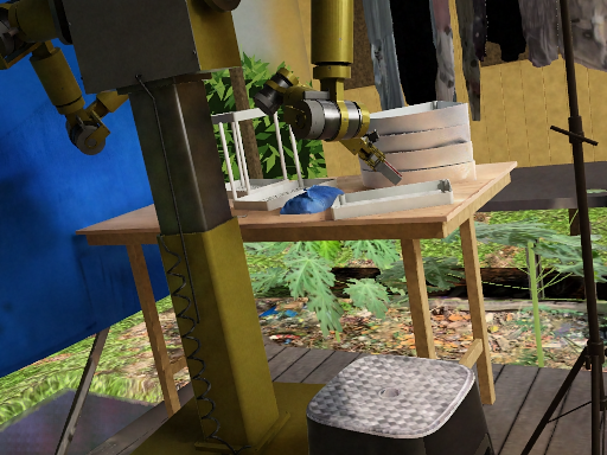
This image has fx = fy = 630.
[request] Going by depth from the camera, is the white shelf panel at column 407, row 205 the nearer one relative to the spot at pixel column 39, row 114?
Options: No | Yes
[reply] Yes
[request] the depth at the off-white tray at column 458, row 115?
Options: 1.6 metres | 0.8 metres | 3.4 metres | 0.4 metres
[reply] 1.6 metres
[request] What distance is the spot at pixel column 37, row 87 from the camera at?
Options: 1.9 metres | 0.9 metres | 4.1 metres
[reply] 1.9 metres
